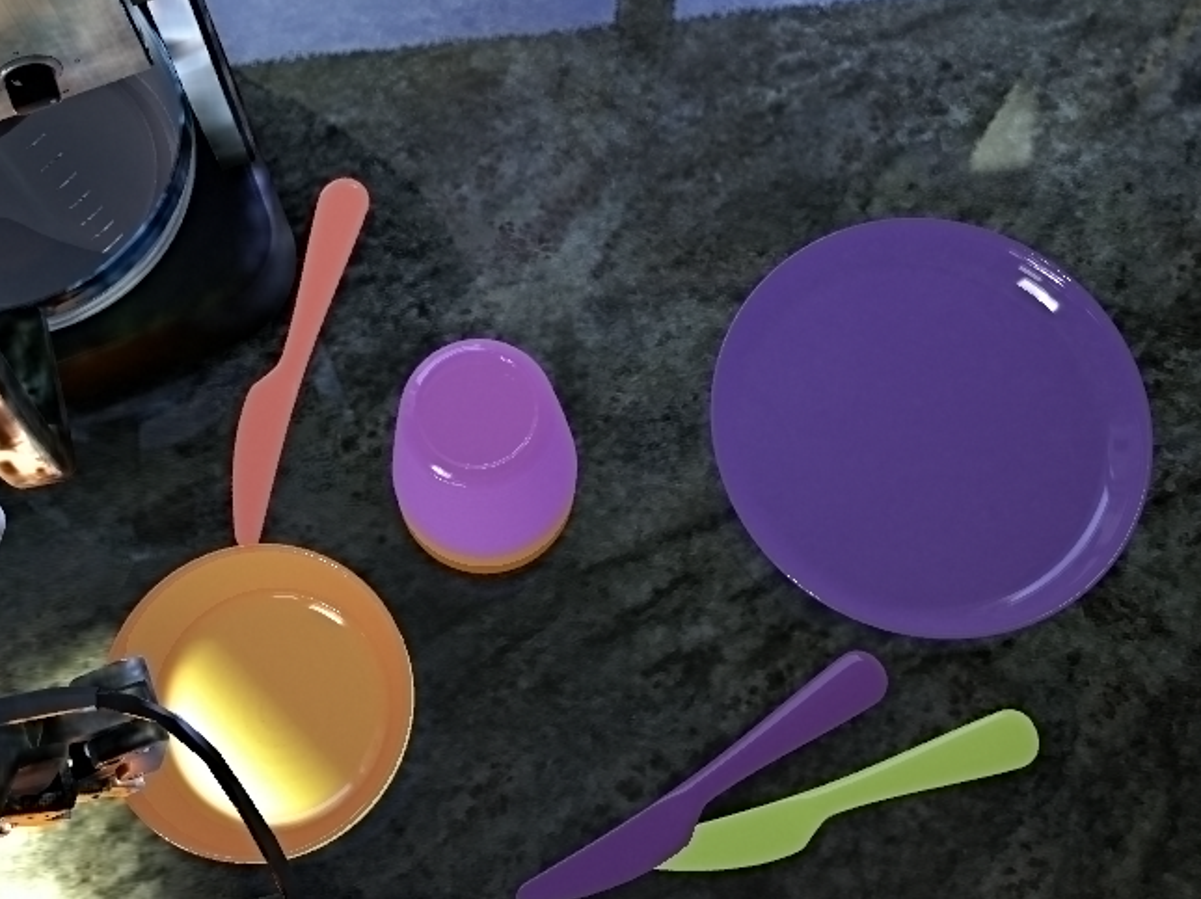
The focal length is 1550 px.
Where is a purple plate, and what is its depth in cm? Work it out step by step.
Position in the image: (842, 395)
Edges: (711, 428), (1152, 428)
Span in pixels = 1152 - 711 = 441 px
Actual span ≈ 18.7 cm
Depth = focal length × actual span / span in pixels = 1550 × 18.7 / 441 = 65.7 cm
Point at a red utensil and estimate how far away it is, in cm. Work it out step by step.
Position in the image: (254, 427)
Edges: (234, 523), (348, 179)
Span in pixels = √((348 - 234)² + (523 - 179)²) = 362 px
Actual span ≈ 16.5 cm
Depth = focal length × actual span / span in pixels = 1550 × 16.5 / 362 = 70.6 cm
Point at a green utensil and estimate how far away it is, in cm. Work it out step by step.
Position in the image: (1012, 749)
Edges: (665, 869), (1037, 729)
Span in pixels = √((1037 - 665)² + (869 - 729)²) = 397 px
Actual span ≈ 16.1 cm
Depth = focal length × actual span / span in pixels = 1550 × 16.1 / 397 = 62.9 cm
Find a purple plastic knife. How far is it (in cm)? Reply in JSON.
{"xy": [810, 710], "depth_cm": 63.3}
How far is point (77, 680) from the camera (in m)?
0.47
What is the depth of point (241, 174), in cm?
68.1
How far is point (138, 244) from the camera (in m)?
0.62
